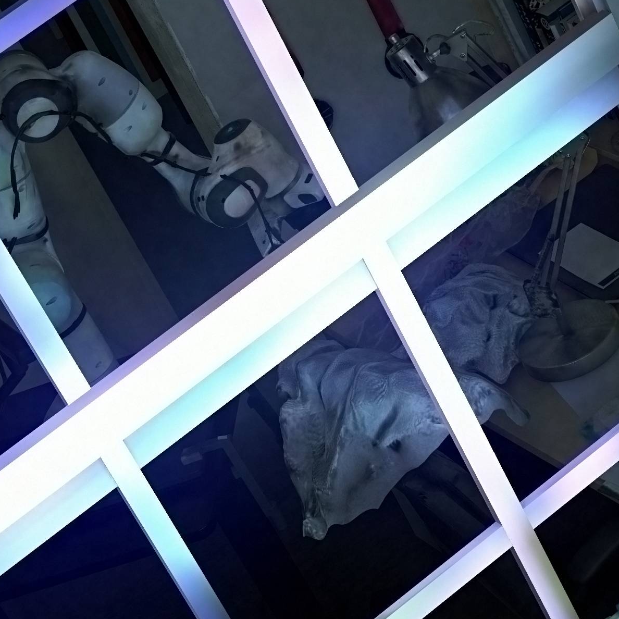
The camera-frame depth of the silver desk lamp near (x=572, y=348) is 412 centimeters.
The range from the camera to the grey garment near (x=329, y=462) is 402 centimeters.
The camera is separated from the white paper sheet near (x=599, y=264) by 430 centimeters.
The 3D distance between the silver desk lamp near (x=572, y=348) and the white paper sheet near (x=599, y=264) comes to 24 centimeters.
